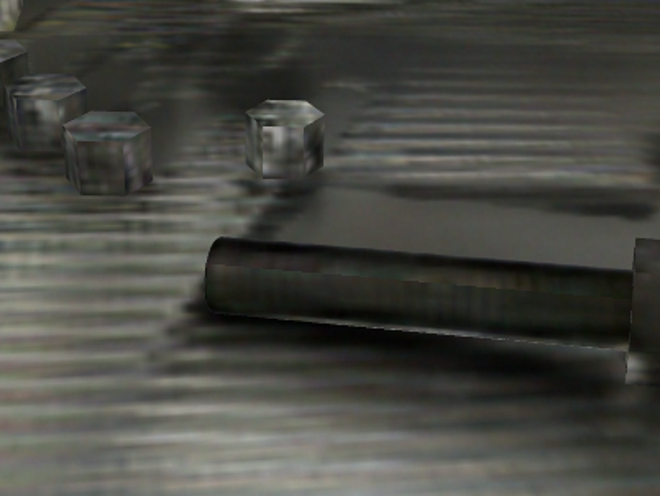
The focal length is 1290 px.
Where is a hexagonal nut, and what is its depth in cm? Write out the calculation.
Position in the image: (286, 146)
Opposite edges: (244, 140), (323, 140)
Size in pixels = 323 - 244 = 79 px
Actual size ≈ 1.4 cm
Depth = focal length × actual size / size in pixels = 1290 × 1.4 / 79 = 22.9 cm
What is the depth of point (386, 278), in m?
0.17
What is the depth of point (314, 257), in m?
0.17
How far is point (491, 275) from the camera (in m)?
0.17
